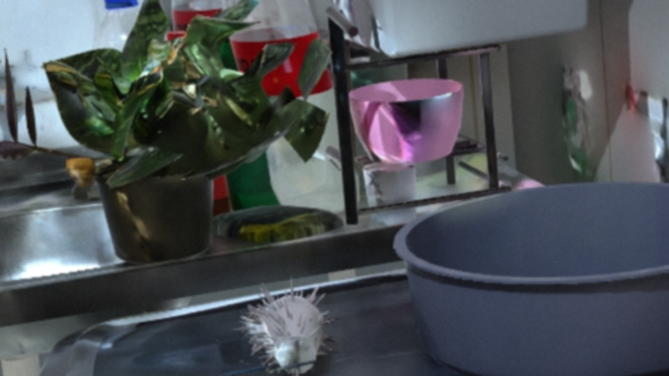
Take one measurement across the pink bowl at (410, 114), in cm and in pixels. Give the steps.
Actual span ~ 12.4 cm
Edges: (354, 125), (461, 117)
Span in the image = sqrt((461 - 354)**2 + (125 - 117)**2) = 107 px
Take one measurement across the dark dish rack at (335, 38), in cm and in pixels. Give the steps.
Actual span ~ 18.3 cm
Edges: (336, 115), (493, 104)
Span in the image = sqrt((493 - 336)**2 + (115 - 104)**2) = 157 px
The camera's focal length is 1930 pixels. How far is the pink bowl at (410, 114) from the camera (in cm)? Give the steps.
Distance = focal length * actual span / span in the image = 1930 * 12.4 / 107 = 223.7 cm
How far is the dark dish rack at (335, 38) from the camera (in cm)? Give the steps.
Distance = focal length * actual span / span in the image = 1930 * 18.3 / 157 = 225.0 cm
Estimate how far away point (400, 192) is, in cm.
217.7
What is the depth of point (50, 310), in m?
2.013
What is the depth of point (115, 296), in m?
2.030
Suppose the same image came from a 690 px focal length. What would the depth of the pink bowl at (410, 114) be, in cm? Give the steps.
Distance = focal length * actual span / span in the image = 690 * 12.4 / 107 = 80.0 cm
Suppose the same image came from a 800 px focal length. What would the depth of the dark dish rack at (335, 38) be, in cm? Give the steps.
Distance = focal length * actual span / span in the image = 800 * 18.3 / 157 = 93.2 cm
